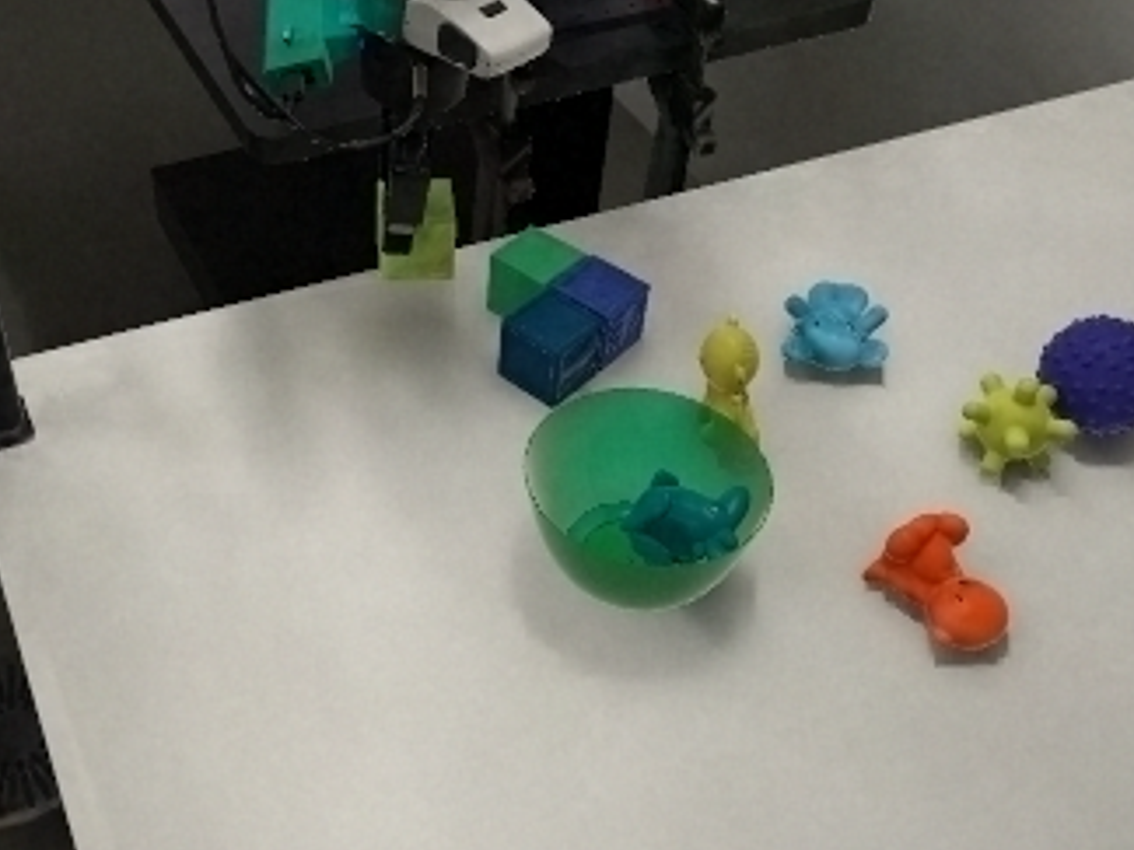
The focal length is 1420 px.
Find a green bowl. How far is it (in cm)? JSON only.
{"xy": [575, 508], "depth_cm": 93.7}
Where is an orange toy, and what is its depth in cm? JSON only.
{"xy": [922, 568], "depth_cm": 88.2}
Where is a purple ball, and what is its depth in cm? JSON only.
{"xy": [1132, 383], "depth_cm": 96.1}
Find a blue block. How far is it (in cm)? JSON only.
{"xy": [533, 334], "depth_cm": 100.4}
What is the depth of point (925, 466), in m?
0.991
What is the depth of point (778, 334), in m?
1.094
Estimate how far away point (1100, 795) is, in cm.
80.1
